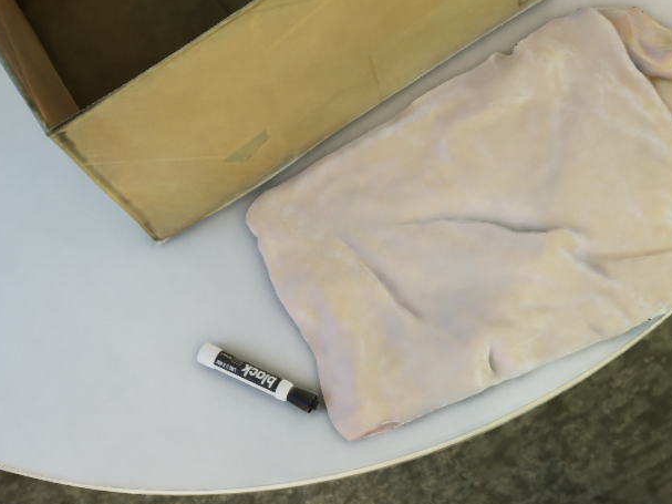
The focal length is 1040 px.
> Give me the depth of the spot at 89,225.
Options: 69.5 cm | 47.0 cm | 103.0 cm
103.0 cm
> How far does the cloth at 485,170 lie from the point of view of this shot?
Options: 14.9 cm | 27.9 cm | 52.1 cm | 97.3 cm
97.3 cm
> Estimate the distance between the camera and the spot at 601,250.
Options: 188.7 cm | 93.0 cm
93.0 cm
